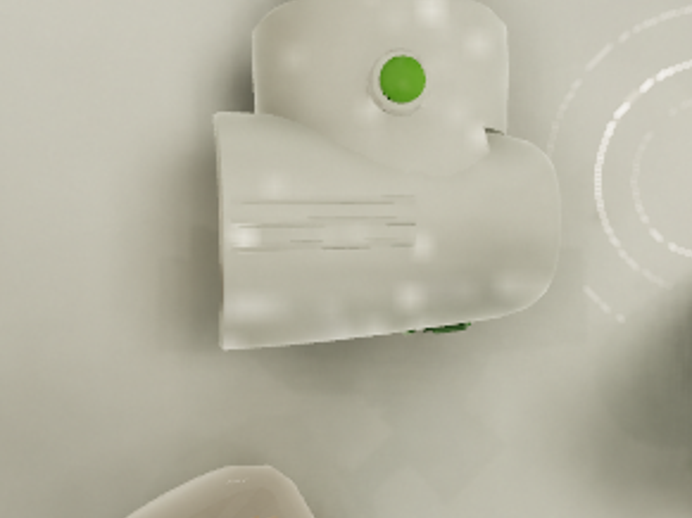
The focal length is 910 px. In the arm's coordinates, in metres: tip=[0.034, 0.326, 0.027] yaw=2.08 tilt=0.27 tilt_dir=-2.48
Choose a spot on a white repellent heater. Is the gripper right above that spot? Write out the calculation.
White repellent heater: at (419, 203)
Spot straight below the gripper: (330, 274)
Offset right in the image ≈ 0.013 m
Offset up in the image ≈ 0.010 m
Image right, in the arm's axes = (cos(yaw), sin(yaw)) = (cos(2.08), sin(2.08)) = (-0.487, 0.873)
Image up, in the arm's axes = (-sin(yaw), cos(yaw)) = (-0.873, -0.487)
Move = offset right · image right + offset up · image up = 0.013 · (-0.487, 0.873) + 0.010 · (-0.873, -0.487) = (-0.015, 0.006) m
Goal = tip + move = (0.034, 0.326) + (-0.015, 0.006) = (0.019, 0.332) m
Length of the move = √((-0.015)² + 0.006²) = 0.016 m
Lined up (within 0.02 m)? 0.016 < 0.02, so yes
